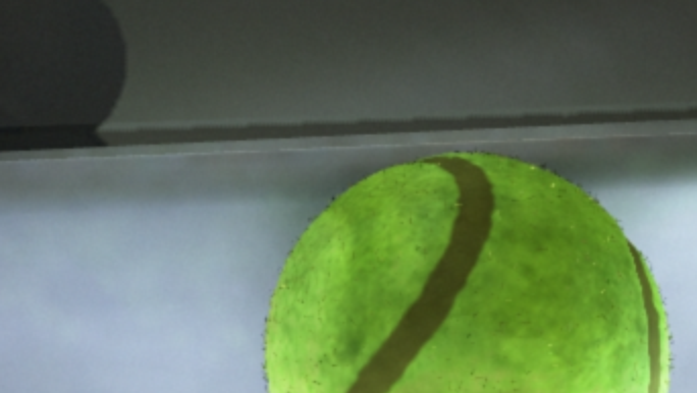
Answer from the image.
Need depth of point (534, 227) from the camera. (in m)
0.178 m
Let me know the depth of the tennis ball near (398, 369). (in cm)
17.3 cm
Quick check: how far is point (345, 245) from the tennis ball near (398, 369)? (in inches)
0.8 in
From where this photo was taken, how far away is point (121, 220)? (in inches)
8.7 in
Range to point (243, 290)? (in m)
0.233 m
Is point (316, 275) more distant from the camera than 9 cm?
yes
